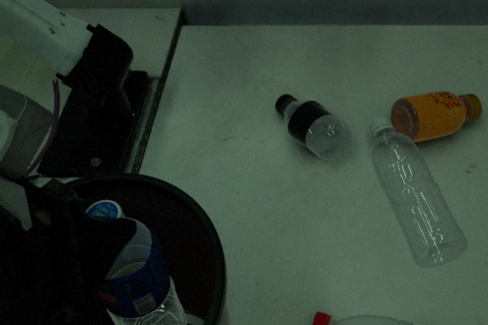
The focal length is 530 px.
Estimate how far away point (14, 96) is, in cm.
27.0
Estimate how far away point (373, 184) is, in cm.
71.7
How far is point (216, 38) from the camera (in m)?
0.935
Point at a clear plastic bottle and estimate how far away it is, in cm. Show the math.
Location: (400, 170)
Opposite edges: (378, 127), (446, 262)
Apparent size = √((446 − 378)² + (262 − 127)²) = 151 px
Physical size ≈ 19.8 cm
Depth = focal length × physical size ÷ apparent size = 530 × 19.8 ÷ 151 = 69.5 cm
